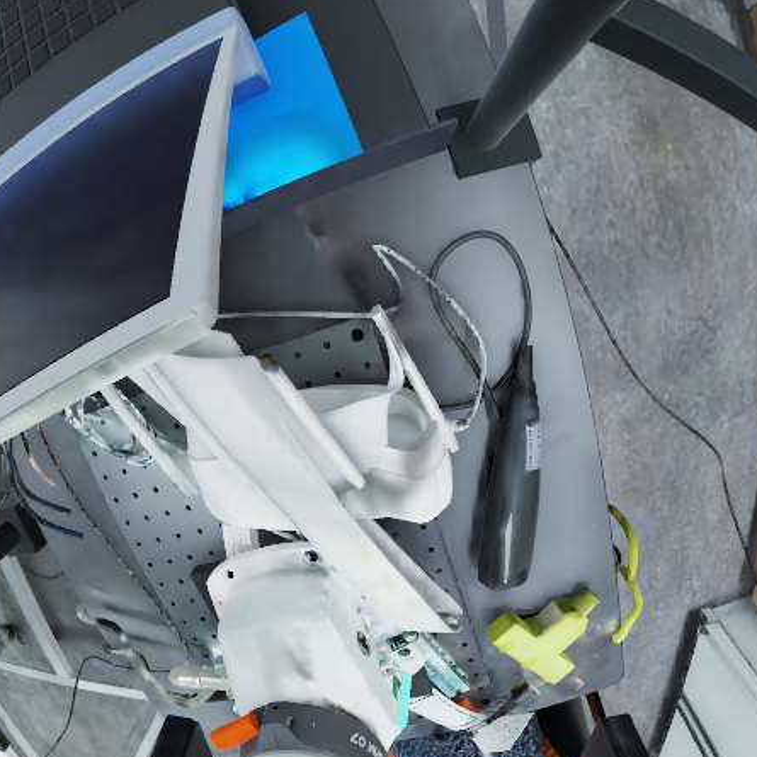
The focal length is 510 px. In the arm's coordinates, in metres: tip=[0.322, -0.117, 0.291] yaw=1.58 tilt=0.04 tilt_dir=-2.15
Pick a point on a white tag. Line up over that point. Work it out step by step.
White tag: pixel (504, 734)
Spot straight below the gripper: (403, 396)
Error right in the image ~ 0.108 m
Error up in the image ~ -0.346 m
Image right, in the arm's axes = (cos(yaw), sin(yaw)) = (cos(1.58), sin(1.58)) = (-0.009, 1.000)
Image up, in the arm's axes = (-sin(yaw), cos(yaw)) = (-1.000, -0.009)
Move = error right * image right + error up * image up = 0.108 * (-0.009, 1.000) + (-0.346) * (-1.000, -0.009) = (0.345, 0.111) m
Goal = tip + move = (0.322, -0.117) + (0.345, 0.111) = (0.667, -0.006) m
Distance to move = sqrt(0.345**2 + 0.111**2) = 0.362 m
Lined up already (within 0.02 m)? 0.362 >= 0.02, so no
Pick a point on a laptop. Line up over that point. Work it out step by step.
Laptop: pixel (119, 50)
Spot straight below the gripper: (403, 396)
Error right in the image ~ -0.180 m
Error up in the image ~ 0.246 m
Image right, in the arm's axes = (cos(yaw), sin(yaw)) = (cos(1.58), sin(1.58)) = (-0.009, 1.000)
Image up, in the arm's axes = (-sin(yaw), cos(yaw)) = (-1.000, -0.009)
Move = error right * image right + error up * image up = -0.180 * (-0.009, 1.000) + 0.246 * (-1.000, -0.009) = (-0.244, -0.182) m
Goal = tip + move = (0.322, -0.117) + (-0.244, -0.182) = (0.078, -0.299) m
Distance to move = sqrt((-0.244)**2 + (-0.182)**2) = 0.304 m
Lined up already (within 0.02 m)? 0.304 >= 0.02, so no
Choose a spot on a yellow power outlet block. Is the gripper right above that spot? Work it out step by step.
Yellow power outlet block: pixel (540, 647)
Spot straight below the gripper: (403, 396)
Error right in the image ~ 0.139 m
Error up in the image ~ -0.260 m
Image right, in the arm's axes = (cos(yaw), sin(yaw)) = (cos(1.58), sin(1.58)) = (-0.009, 1.000)
Image up, in the arm's axes = (-sin(yaw), cos(yaw)) = (-1.000, -0.009)
Move = error right * image right + error up * image up = 0.139 * (-0.009, 1.000) + (-0.260) * (-1.000, -0.009) = (0.259, 0.141) m
Goal = tip + move = (0.322, -0.117) + (0.259, 0.141) = (0.581, 0.024) m
Distance to move = sqrt(0.259**2 + 0.141**2) = 0.295 m
Lined up (within 0.02 m)? 0.295 >= 0.02, so no
